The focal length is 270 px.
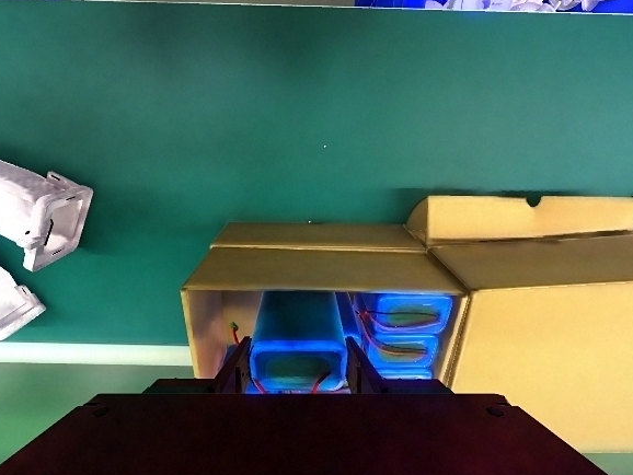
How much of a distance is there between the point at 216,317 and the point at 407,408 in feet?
0.707

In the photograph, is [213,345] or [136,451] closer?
[136,451]

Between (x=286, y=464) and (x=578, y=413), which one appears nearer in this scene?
(x=286, y=464)

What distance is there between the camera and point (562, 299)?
0.202 meters

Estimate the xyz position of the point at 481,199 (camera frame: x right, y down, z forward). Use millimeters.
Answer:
(156, -35, 274)

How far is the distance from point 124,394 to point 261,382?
8.4 cm

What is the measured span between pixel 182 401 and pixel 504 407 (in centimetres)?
10.3

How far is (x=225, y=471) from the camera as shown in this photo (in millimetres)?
57

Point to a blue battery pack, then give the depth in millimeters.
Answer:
[312, 338], 151 millimeters

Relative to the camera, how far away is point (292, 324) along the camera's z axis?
0.532 ft

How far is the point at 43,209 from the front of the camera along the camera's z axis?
0.769 ft

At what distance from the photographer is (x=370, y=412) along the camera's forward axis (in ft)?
0.267

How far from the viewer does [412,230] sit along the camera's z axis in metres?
0.304

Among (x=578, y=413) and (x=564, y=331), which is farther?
(x=578, y=413)

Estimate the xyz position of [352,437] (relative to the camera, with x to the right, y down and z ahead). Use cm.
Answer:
(0.9, 5.4, 7.0)

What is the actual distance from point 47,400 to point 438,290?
2.114 ft

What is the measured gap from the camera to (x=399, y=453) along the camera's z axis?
2.58 inches

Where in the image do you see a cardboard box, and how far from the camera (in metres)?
(323, 241), 0.271 metres

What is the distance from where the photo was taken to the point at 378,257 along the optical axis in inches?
9.83
